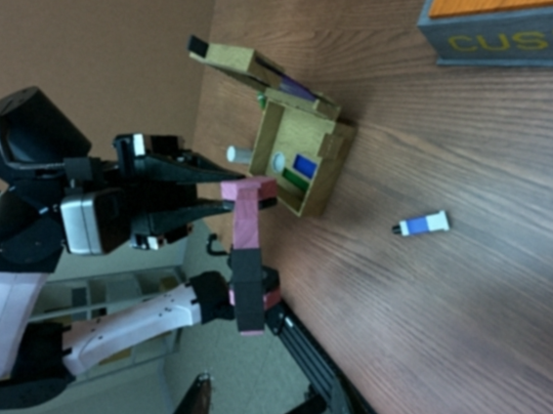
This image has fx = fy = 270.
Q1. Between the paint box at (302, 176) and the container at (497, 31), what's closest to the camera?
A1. The container.

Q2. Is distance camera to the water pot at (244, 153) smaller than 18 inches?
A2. No.

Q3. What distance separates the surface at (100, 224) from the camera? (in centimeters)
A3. 16.9 centimeters.

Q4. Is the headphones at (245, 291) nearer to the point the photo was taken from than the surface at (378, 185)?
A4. Yes.

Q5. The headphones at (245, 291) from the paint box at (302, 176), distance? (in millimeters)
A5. 362 millimeters.

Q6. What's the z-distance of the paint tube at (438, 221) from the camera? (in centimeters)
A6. 31.0 centimeters.

